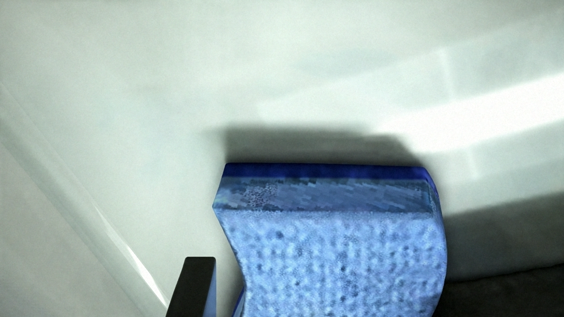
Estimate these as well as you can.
Operator: In the end effector's frame, what displacement reaches point (526,171)? Measure in centimeters.
Robot: 5.0 centimetres right; 1.6 centimetres up; 4.2 centimetres forward
Operator: Need to know: does aligning with point (260,46) require a leftward move of the jaws? Return a boolean.
Robot: true
Operator: Camera-to-point (260,46) range? Measure in centimeters.
Robot: about 19.4 centimetres
Operator: Please estimate how far point (116,310) lies ahead of the gripper tips along its pointing axis. Measure in centimeters.
Robot: about 5.0 centimetres
Operator: Point (116,310): lateral and vertical shift needed to align the TCP? Measure in centimeters.
Robot: 8.3 centimetres left; 3.6 centimetres down
